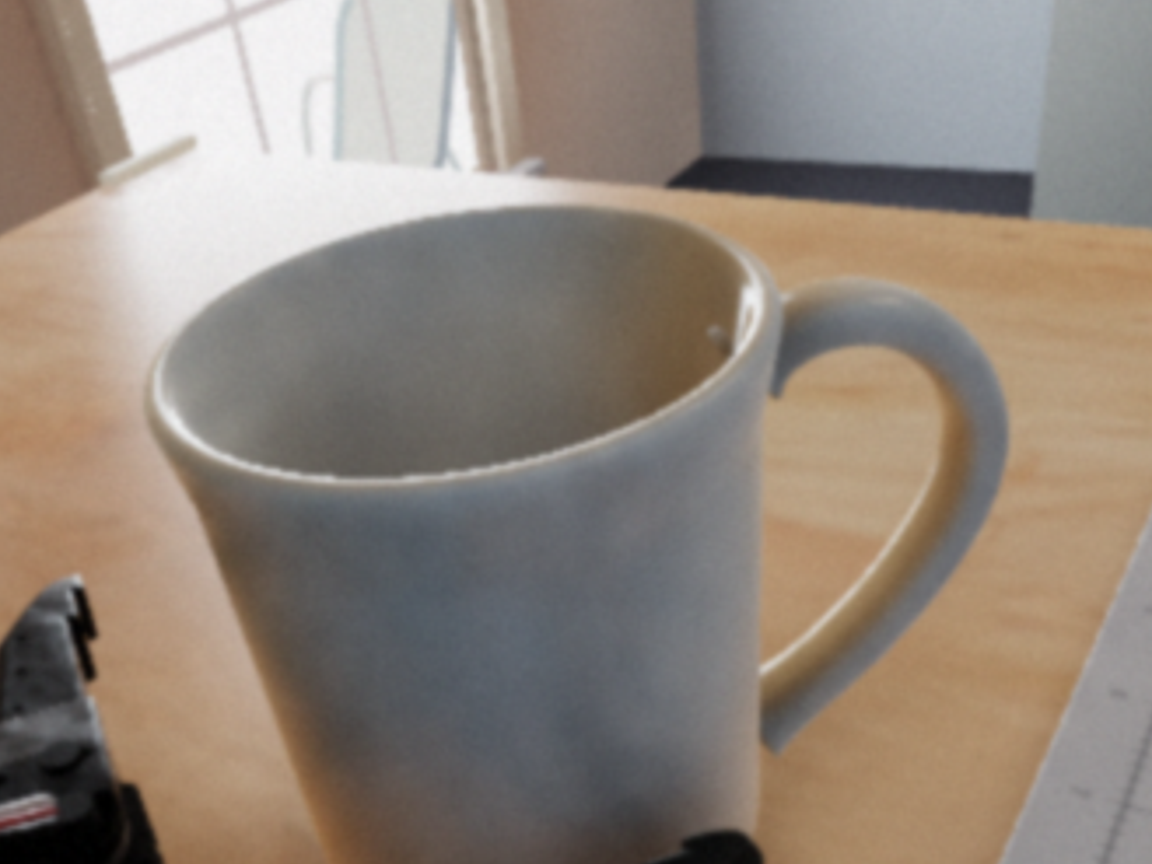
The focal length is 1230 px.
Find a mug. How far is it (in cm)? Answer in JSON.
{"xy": [407, 585], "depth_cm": 13.2}
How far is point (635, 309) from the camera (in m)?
0.180
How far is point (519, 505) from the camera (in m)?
0.124
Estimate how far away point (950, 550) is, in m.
0.179
